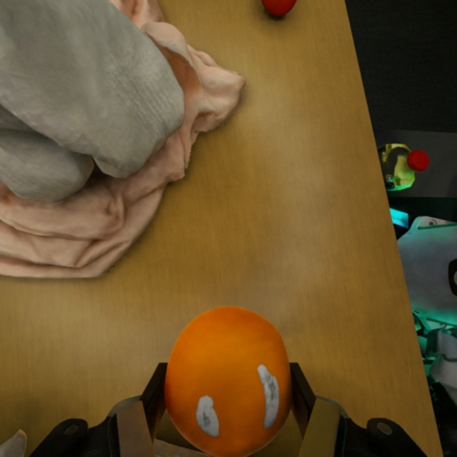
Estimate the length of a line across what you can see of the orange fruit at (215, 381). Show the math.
True span ≈ 6.8 cm
Opposite edges: (165, 381), (291, 381)
Span in pixels = 291 - 165 = 126 px
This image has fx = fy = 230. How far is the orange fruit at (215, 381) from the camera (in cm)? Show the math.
Distance = focal length × true span / span in pixels = 230 × 6.8 / 126 = 12.4 cm
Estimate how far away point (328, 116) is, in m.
0.278
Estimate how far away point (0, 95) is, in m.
0.102
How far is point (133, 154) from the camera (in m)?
0.154
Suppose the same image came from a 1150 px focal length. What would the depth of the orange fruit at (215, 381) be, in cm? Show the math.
Distance = focal length × true span / span in pixels = 1150 × 6.8 / 126 = 62.1 cm
